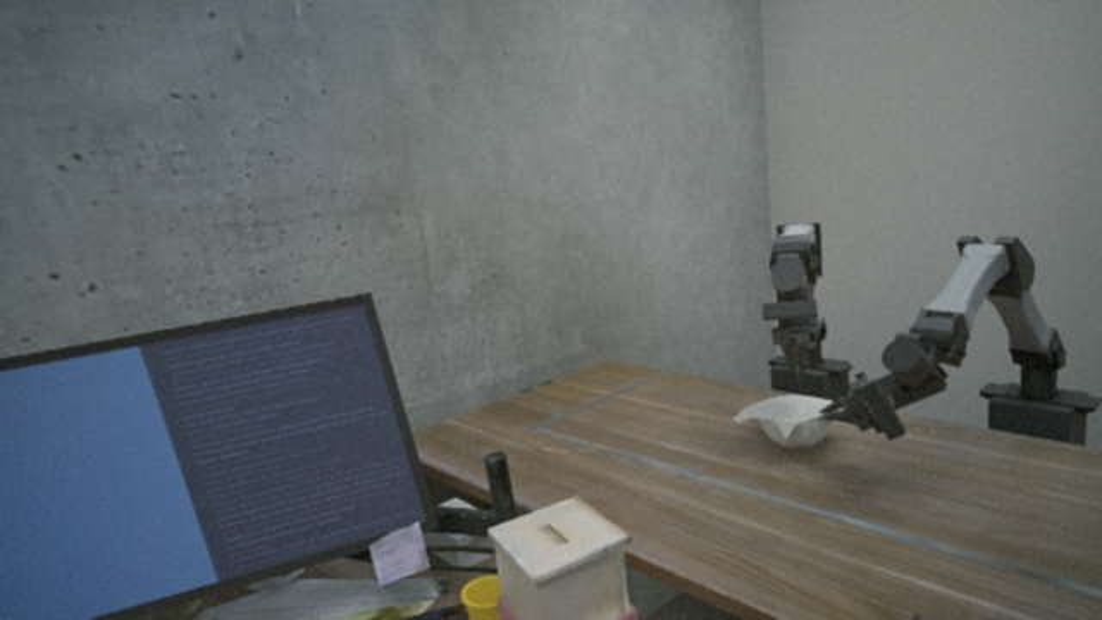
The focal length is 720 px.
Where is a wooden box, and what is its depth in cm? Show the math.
Pixel: (563, 550)
Opposite edges: (495, 558), (625, 558)
Size in pixels = 625 - 495 = 130 px
True size: about 17.7 cm
Distance = focal length * true size / size in pixels = 720 * 17.7 / 130 = 98.0 cm
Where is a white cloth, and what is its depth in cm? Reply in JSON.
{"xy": [779, 412], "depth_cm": 136.2}
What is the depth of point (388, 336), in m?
1.603
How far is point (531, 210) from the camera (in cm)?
184.9
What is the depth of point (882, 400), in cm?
109.9
